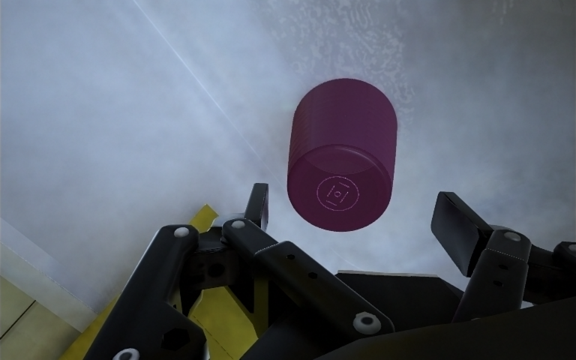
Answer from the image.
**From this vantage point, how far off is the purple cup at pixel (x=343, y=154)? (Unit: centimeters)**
approximately 16.5 centimeters

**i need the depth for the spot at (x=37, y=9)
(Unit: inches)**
approximately 6.9 inches

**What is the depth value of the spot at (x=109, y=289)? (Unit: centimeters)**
approximately 15.8 centimeters

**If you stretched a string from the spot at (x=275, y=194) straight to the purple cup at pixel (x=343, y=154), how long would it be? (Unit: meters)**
approximately 0.117 meters

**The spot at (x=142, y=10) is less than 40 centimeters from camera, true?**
yes

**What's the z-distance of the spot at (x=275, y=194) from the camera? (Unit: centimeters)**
approximately 27.3 centimeters

